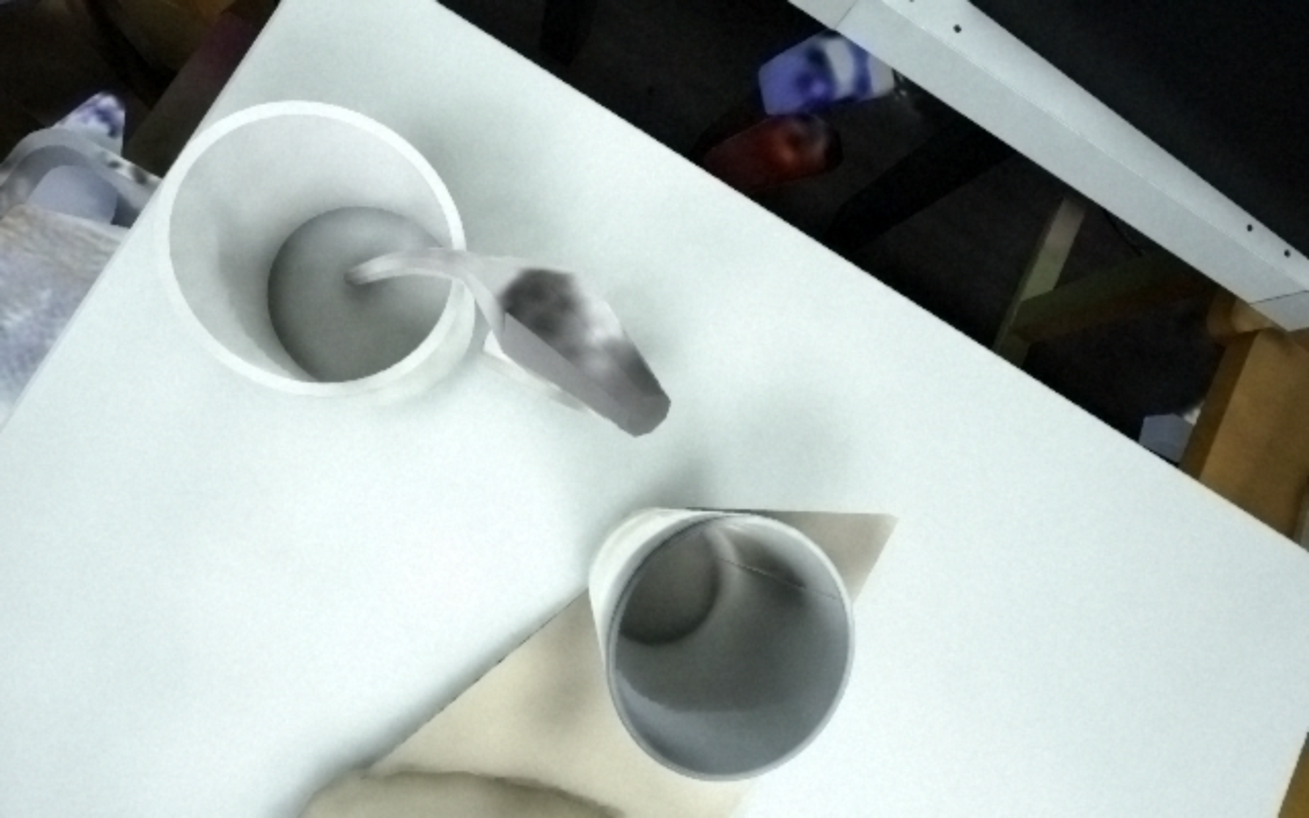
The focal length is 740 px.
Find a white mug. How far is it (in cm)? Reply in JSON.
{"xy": [365, 191], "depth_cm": 22.7}
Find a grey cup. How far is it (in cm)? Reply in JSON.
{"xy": [753, 686], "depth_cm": 20.5}
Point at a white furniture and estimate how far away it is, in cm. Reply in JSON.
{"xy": [1093, 138], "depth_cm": 43.2}
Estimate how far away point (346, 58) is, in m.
0.249
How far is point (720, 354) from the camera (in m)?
0.275
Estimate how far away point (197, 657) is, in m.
0.231
